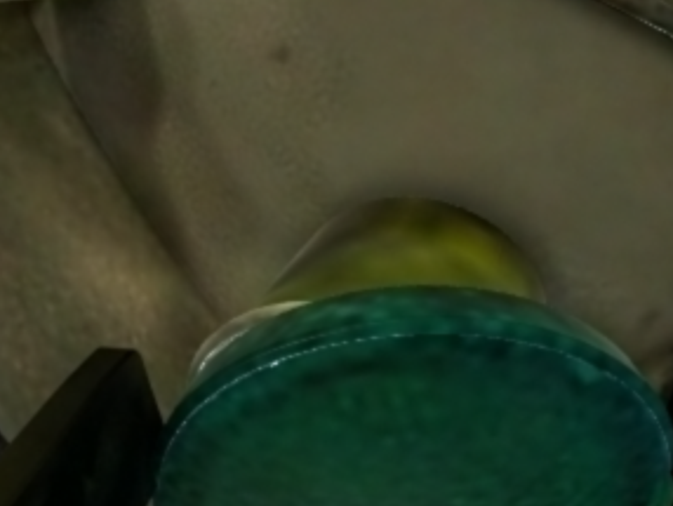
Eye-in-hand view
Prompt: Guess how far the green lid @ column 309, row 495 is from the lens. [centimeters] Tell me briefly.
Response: About 6.1 cm from the camera.

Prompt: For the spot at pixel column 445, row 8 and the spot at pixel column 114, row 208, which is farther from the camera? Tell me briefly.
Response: The spot at pixel column 114, row 208, by depth.

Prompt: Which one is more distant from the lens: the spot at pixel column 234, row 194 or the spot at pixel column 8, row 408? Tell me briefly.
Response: The spot at pixel column 234, row 194 is deeper.

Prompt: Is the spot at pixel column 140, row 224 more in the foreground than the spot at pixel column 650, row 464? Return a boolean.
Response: False

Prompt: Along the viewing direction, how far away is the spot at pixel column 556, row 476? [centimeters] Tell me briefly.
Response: It's roughly 5.6 cm from the lens.

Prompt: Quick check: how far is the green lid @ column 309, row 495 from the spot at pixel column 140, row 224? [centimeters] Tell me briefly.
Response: Roughly 13.6 cm in a straight line.

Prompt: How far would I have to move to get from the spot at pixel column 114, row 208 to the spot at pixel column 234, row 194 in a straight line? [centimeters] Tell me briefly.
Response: Approximately 5.0 cm.

